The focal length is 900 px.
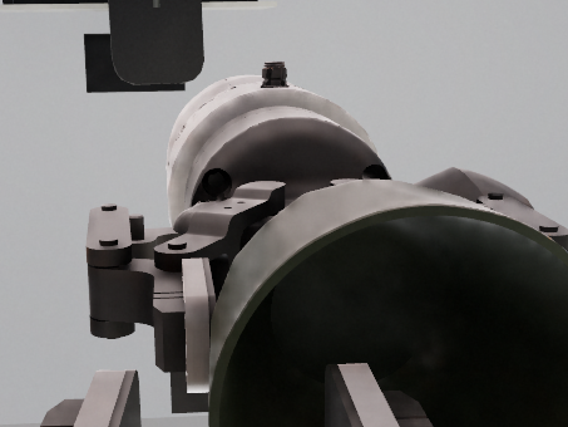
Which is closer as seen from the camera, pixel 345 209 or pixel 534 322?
pixel 345 209

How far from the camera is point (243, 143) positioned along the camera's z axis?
1.000ft

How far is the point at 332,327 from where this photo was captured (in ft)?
0.727

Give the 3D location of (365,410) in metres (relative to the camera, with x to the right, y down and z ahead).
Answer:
(0.012, 0.029, 0.133)

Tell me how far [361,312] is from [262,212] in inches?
2.24

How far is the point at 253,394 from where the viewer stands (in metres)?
0.206

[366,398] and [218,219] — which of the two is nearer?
[366,398]

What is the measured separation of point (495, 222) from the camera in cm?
15.5

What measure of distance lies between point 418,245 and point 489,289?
2.0 centimetres

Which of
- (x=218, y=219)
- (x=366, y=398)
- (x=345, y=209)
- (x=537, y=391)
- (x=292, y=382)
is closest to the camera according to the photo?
(x=366, y=398)

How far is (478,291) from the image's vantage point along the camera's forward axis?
213 mm

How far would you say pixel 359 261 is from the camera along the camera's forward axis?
21.9 centimetres

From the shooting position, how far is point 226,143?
307 mm

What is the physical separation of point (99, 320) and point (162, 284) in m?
0.029

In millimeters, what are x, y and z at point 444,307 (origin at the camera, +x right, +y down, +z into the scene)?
(39, 23, 222)

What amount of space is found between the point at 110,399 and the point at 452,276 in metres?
0.106

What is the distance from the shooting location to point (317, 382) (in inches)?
8.81

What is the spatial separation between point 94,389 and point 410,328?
4.09 inches

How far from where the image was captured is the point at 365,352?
0.735ft

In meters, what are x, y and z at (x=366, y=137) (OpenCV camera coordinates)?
(0.032, -0.030, 0.360)

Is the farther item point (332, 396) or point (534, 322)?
point (534, 322)

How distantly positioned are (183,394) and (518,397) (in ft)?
0.575

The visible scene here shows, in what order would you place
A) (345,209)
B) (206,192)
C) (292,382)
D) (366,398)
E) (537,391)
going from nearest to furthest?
(366,398) → (345,209) → (537,391) → (292,382) → (206,192)
